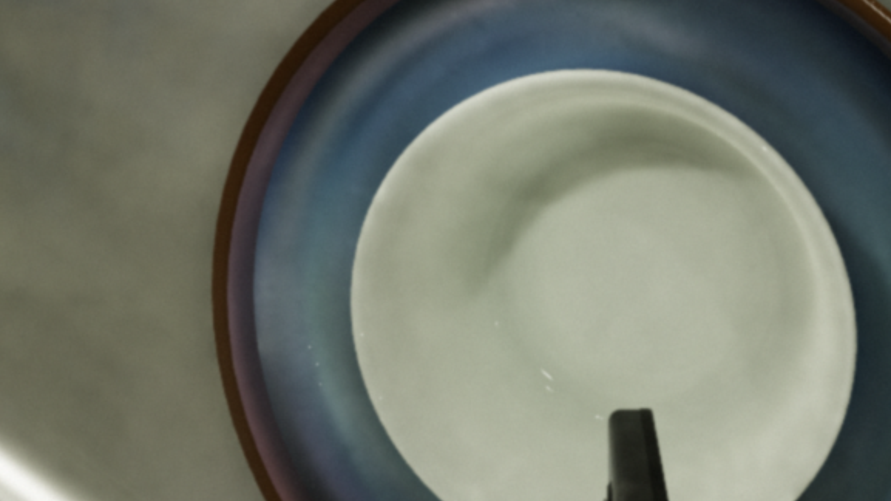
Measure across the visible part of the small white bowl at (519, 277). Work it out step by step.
Actual span ≈ 11.6 cm
Edges: (352, 284), (857, 341)
Span in the image = √((857 - 352)² + (341 - 284)²) = 508 px
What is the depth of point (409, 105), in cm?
29.4
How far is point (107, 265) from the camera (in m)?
0.338
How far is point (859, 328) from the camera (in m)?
0.278
